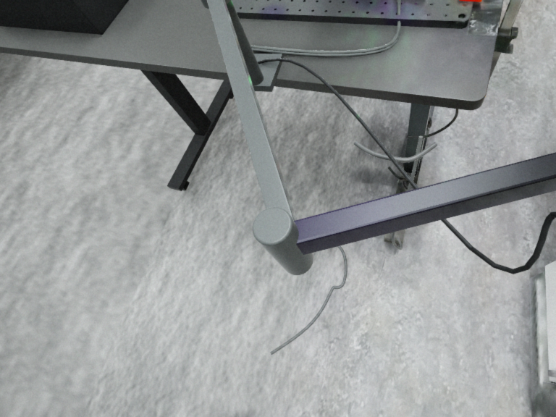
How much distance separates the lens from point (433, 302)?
1006 millimetres

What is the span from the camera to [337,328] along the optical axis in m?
1.068

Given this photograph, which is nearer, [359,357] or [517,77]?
[359,357]

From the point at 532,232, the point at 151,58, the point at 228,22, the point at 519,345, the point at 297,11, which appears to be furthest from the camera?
the point at 532,232

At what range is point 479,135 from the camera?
1.192 meters

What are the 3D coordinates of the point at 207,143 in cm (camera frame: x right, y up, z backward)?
(-33.4, 31.3, -158.5)

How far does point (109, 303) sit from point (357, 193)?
1.098 m

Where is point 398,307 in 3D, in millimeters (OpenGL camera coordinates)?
(409, -335, -1034)

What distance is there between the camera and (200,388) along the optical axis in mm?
1128

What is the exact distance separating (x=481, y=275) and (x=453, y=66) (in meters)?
0.811

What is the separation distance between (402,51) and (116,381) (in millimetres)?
1393

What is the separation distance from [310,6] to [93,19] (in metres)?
0.471

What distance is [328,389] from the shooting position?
3.290ft

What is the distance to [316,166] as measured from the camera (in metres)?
1.353

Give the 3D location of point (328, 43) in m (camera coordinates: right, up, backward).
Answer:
(0.089, 0.289, -0.548)

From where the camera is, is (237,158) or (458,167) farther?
(237,158)

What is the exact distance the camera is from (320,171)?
1.338 meters

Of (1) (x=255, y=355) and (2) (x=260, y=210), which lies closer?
(1) (x=255, y=355)

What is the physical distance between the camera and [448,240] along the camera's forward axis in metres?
1.069

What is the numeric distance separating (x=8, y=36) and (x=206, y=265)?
34.55 inches

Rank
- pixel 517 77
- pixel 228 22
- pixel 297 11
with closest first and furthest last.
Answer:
pixel 228 22 → pixel 297 11 → pixel 517 77

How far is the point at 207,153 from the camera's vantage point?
1.560 metres

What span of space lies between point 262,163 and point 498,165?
1.221 m
